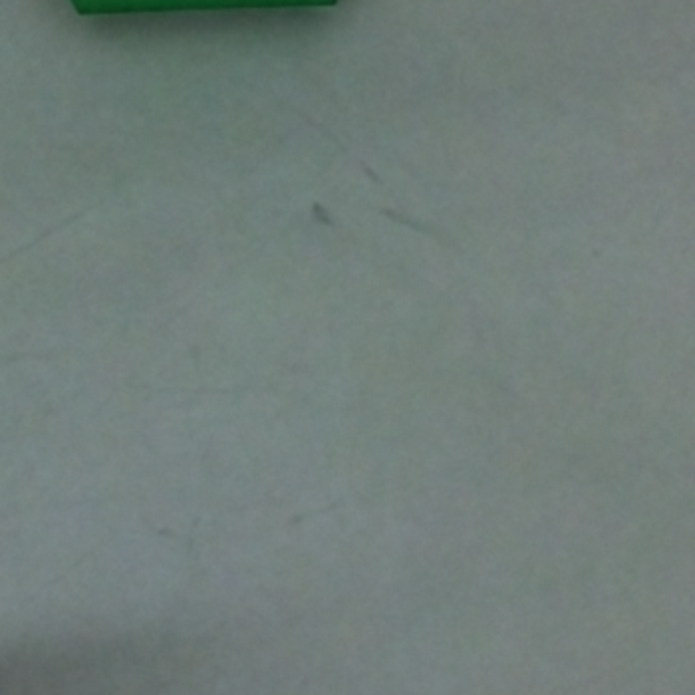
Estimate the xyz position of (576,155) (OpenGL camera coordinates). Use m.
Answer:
(0.043, 0.036, -0.299)

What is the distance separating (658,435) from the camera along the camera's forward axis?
29.1cm

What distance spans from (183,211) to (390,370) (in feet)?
0.162

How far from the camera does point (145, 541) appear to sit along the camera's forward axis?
0.959ft

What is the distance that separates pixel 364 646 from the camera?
28.8 centimetres

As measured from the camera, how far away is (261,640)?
11.36 inches

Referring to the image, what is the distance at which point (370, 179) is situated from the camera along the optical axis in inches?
11.83

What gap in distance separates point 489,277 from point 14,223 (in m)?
0.090

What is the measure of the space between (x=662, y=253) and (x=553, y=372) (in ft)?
0.098

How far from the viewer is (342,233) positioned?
29.9 cm

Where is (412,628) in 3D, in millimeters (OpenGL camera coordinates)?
(12, -51, -288)

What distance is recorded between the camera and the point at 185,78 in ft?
1.000

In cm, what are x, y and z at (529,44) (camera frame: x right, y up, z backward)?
(3.4, 5.7, -30.3)

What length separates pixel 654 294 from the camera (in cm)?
29.5

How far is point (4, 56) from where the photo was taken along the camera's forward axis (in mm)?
307

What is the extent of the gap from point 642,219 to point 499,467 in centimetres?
5.3

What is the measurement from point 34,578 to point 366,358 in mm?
74
